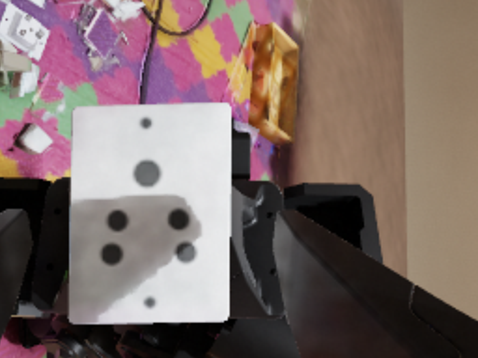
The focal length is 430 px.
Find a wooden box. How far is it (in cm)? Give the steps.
Position in the image: (277, 105)
Edges: (270, 141), (277, 26)
Apparent size = √((277 − 270)² + (141 − 26)²) = 115 px
Physical size ≈ 25.2 cm
Depth = focal length × physical size / apparent size = 430 × 25.2 / 115 = 94.2 cm
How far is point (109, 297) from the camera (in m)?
0.113
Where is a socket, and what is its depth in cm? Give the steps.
Position in the image: (120, 243)
Edges: (150, 104), (150, 322)
Apparent size = 322 − 104 = 218 px
Physical size ≈ 5.7 cm
Depth = focal length × physical size / apparent size = 430 × 5.7 / 218 = 11.2 cm
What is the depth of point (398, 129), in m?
1.837
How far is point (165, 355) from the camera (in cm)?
29.2
